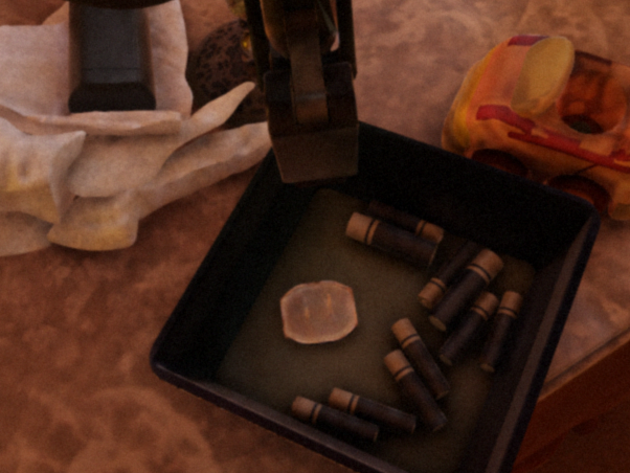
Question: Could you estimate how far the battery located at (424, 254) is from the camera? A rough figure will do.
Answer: 45 centimetres.

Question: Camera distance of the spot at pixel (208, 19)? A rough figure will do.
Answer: 56 centimetres.

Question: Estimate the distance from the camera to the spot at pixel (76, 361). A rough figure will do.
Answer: 44 centimetres.

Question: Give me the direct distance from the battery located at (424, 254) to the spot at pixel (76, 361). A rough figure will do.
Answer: 20 centimetres.

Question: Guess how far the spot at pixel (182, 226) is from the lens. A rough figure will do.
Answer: 48 centimetres.

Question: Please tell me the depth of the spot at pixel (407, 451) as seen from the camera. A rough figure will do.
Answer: 41 centimetres.

